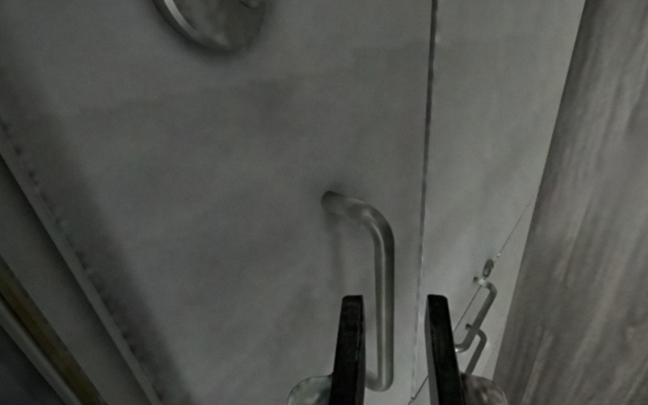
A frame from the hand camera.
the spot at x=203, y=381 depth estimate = 11.3 centimetres
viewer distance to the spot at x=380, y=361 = 14.8 centimetres
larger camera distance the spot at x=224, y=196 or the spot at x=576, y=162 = The spot at x=576, y=162
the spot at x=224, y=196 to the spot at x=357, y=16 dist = 7.7 centimetres
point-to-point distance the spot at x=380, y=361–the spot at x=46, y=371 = 11.4 centimetres
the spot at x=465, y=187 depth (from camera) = 25.2 centimetres
